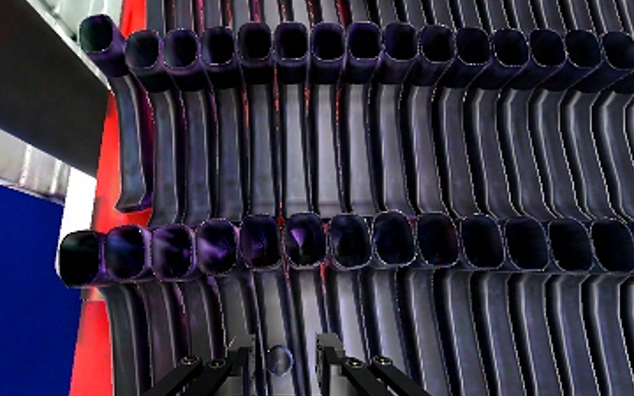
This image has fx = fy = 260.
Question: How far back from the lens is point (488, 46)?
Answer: 0.21 m

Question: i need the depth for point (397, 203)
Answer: 0.20 m

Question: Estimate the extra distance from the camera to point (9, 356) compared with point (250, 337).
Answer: 0.38 m

